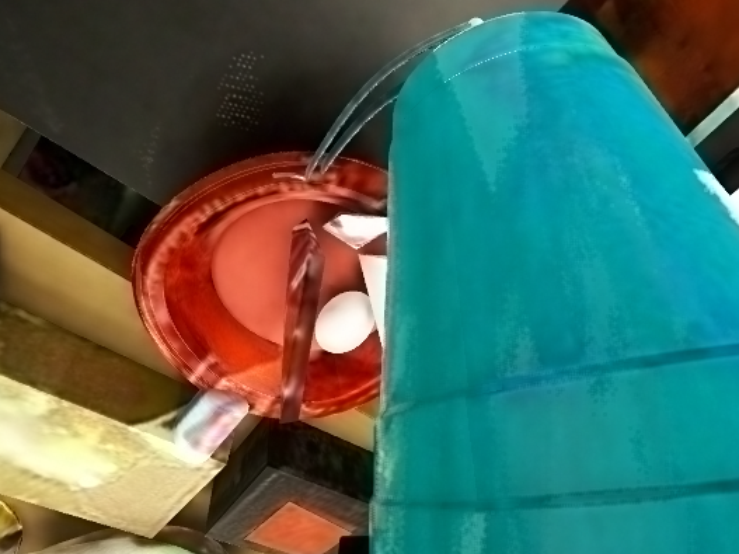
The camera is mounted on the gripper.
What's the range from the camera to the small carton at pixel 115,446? about 26.4cm
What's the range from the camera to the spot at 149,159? about 24.2cm
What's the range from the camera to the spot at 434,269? about 7.8cm
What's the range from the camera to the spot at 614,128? about 7.5cm
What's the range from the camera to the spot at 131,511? about 29.7cm
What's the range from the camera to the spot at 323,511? about 31.9cm
